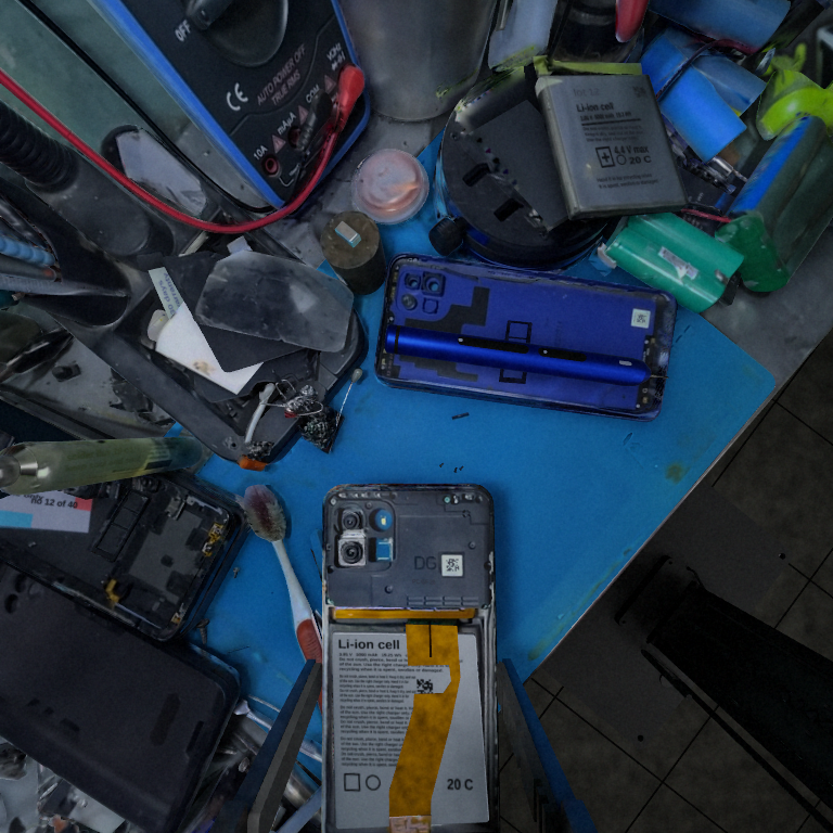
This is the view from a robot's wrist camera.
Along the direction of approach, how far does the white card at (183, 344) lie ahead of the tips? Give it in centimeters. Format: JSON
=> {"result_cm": 2.0}
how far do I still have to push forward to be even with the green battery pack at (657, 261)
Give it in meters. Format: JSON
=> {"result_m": 0.035}
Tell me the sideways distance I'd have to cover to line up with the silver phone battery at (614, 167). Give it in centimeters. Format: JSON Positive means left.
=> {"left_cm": -10.2}
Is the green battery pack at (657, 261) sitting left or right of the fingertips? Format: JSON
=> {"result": "right"}
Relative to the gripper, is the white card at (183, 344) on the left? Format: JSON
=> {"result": true}
